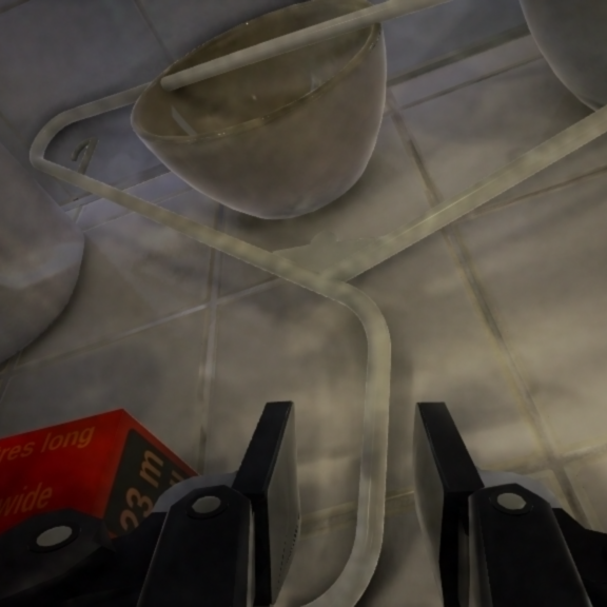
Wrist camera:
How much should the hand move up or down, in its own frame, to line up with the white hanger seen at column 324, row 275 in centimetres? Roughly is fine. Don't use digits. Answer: three centimetres up
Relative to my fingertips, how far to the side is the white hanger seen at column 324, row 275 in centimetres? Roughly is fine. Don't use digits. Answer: one centimetre to the left
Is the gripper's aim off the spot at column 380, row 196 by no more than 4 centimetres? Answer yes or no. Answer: no
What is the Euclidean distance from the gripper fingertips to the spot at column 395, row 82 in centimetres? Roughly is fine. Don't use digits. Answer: twenty-seven centimetres
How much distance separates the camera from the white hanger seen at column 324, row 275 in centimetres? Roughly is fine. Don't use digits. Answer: seventeen centimetres
